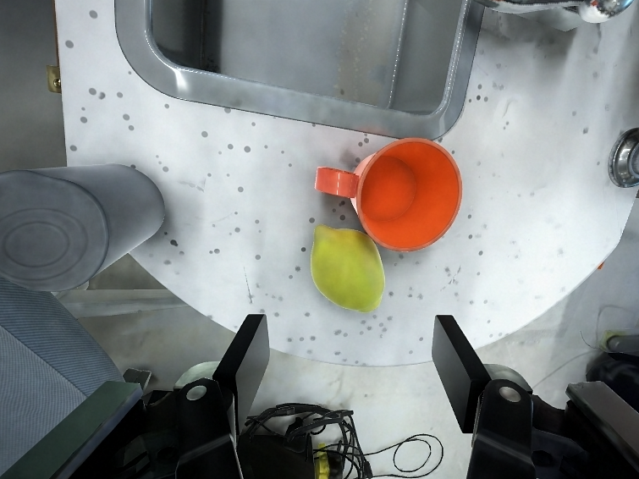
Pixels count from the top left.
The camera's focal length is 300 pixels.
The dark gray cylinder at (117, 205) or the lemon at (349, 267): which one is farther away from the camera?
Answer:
The lemon.
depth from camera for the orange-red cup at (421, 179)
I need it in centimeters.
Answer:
17.8cm.
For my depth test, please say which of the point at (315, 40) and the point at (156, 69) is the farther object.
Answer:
The point at (315, 40).
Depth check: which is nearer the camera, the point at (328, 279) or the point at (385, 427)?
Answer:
The point at (328, 279).
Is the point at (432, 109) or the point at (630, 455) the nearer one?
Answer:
The point at (630, 455).
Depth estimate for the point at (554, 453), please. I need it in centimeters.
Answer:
7.1cm.
